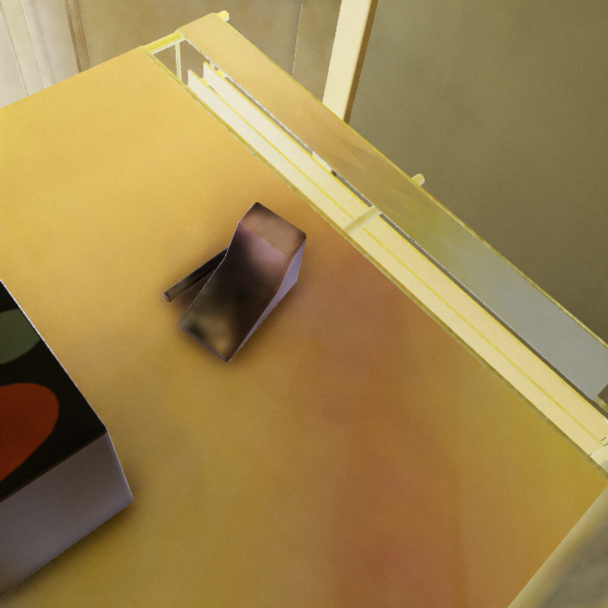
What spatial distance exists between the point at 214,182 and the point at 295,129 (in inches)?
2.16

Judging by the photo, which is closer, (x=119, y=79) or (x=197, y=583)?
(x=197, y=583)

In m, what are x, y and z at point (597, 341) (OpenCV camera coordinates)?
(0.132, 0.017, 0.300)

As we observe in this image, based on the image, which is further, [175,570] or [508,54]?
[508,54]

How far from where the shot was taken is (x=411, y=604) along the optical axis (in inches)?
9.30

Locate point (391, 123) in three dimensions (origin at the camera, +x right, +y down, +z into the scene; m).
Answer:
(0.048, -0.098, 0.361)

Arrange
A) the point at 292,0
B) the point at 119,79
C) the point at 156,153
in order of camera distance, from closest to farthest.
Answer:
the point at 156,153 → the point at 119,79 → the point at 292,0

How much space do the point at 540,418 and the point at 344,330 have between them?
0.090 meters

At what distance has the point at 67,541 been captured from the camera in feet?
0.740

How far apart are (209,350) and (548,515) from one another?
0.490 feet

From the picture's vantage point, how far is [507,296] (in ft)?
1.006

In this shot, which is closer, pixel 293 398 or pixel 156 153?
pixel 293 398

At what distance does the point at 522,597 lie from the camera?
24.7cm

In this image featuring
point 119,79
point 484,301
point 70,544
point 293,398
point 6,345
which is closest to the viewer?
point 6,345

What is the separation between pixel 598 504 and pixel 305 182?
200mm

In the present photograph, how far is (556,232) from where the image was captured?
0.317 m

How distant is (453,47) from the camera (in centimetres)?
30.2

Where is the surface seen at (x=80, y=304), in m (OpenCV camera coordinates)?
(-0.095, 0.000, 0.282)

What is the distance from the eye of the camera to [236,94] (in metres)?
0.368

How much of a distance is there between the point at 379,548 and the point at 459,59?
0.214 meters

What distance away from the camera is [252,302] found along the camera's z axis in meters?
0.276

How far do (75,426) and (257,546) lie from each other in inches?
3.74

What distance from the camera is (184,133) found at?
337 mm
